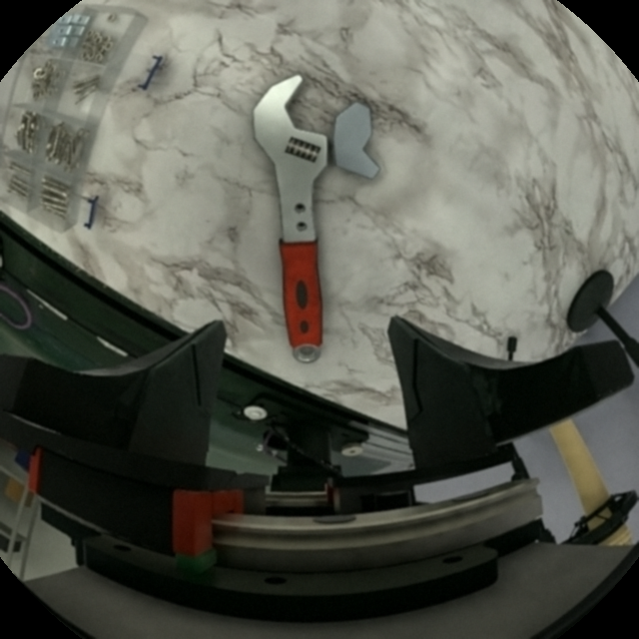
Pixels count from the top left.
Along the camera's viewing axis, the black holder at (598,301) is 10 inches out.
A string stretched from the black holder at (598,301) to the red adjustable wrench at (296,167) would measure 17 inches.
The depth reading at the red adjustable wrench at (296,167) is 7 inches.
